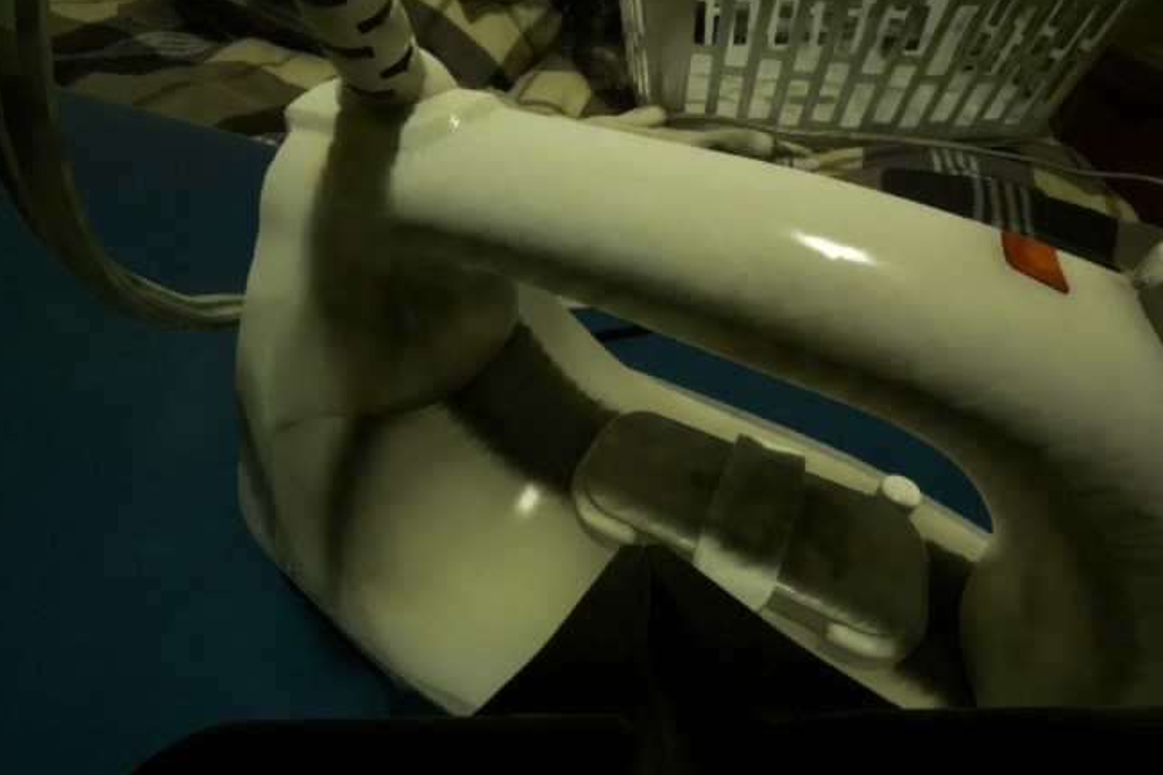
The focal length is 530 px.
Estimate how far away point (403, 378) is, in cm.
10.3
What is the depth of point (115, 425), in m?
0.18
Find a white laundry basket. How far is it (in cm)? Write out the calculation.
Position in the image: (668, 81)
Edge pixels: (624, 38), (1112, 38)
Size in pixels = 1112 − 624 = 488 px
Actual size ≈ 52.6 cm
Distance from the camera = focal length × actual size ÷ size in pixels = 530 × 52.6 ÷ 488 = 57.1 cm
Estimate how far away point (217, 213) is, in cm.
28.7
